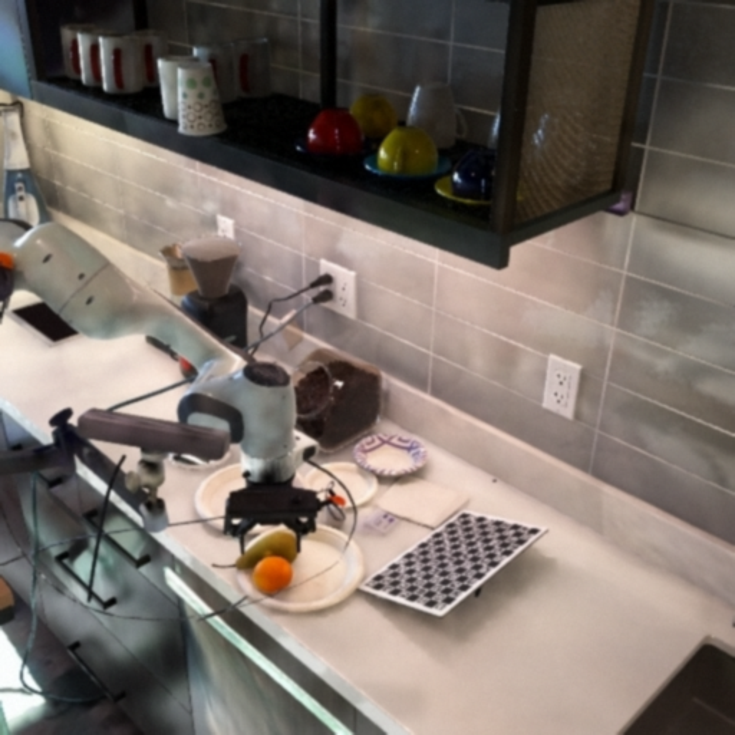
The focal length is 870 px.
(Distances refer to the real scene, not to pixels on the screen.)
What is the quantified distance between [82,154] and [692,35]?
1.929 metres

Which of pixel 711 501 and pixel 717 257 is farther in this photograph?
pixel 711 501

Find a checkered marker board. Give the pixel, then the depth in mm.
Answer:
[427, 577], 1476 mm

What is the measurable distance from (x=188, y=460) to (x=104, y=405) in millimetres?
339

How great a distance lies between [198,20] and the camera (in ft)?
6.612

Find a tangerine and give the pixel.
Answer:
[267,580]

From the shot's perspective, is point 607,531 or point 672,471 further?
point 607,531

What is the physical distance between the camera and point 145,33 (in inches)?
74.79

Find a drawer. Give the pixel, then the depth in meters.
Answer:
(160, 709), 2.007 meters

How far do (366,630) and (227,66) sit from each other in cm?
113.1

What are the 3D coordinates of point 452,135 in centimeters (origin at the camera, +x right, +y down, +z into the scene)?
(14.9, -40.5, 152.7)

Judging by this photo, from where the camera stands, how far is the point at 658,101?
4.260 ft

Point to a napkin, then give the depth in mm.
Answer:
[429,500], 1717 mm

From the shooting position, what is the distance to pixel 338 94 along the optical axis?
177.2cm

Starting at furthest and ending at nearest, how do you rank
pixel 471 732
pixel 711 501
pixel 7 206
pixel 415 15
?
pixel 7 206
pixel 415 15
pixel 711 501
pixel 471 732

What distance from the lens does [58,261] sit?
48.64 inches

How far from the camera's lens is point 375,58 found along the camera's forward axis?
5.473 feet

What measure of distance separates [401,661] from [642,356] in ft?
2.086

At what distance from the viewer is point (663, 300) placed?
140.2 cm

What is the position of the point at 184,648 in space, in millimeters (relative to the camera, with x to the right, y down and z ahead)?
(-372, 571, 1777)

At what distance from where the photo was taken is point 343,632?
141.6 cm
